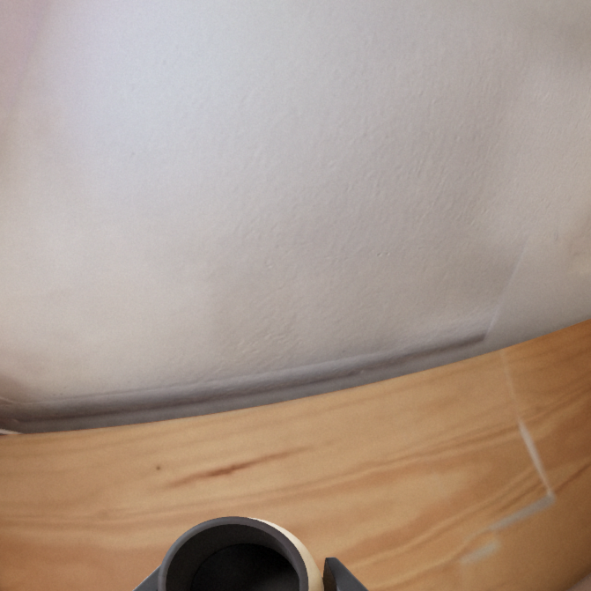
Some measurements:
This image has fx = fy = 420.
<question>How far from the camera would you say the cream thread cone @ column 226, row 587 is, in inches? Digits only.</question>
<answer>3.8</answer>
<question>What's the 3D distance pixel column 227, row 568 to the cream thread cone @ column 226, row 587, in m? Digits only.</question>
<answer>0.006</answer>
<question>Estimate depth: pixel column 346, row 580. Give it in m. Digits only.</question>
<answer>0.086</answer>
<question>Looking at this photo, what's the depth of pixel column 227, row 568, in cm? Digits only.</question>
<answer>10.2</answer>
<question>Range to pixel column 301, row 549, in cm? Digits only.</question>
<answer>9.4</answer>
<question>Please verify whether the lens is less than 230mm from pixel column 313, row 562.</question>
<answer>yes</answer>
